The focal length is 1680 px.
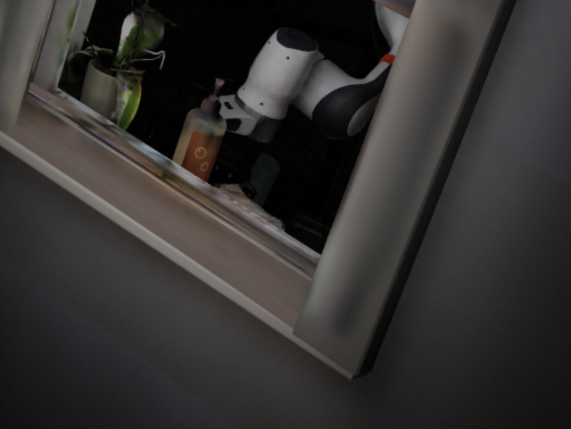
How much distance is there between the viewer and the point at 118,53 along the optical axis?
2576mm

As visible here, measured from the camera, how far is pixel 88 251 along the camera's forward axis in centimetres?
246.6

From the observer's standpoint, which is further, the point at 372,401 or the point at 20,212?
the point at 20,212

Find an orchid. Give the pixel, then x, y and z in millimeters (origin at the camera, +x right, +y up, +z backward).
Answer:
[98, 71], at (-284, 217, -2552)

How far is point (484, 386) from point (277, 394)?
328mm

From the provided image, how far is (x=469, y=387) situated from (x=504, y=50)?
41.8cm

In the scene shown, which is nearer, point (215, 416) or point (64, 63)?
point (215, 416)

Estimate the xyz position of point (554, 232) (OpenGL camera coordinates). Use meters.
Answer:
(0.320, -0.022, -1.992)

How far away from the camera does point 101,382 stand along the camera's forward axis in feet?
8.12

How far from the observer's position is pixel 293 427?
7.412ft

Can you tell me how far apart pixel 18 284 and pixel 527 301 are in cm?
88.6

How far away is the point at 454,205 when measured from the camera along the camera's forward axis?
81.64 inches

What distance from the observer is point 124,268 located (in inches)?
95.47

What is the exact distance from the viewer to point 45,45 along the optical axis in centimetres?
256.1

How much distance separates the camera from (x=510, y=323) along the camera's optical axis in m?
2.04

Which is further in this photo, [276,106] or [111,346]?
[276,106]

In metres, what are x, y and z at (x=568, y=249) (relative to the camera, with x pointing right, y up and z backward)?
(0.335, -0.042, -1.982)

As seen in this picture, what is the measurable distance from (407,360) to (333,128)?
641mm
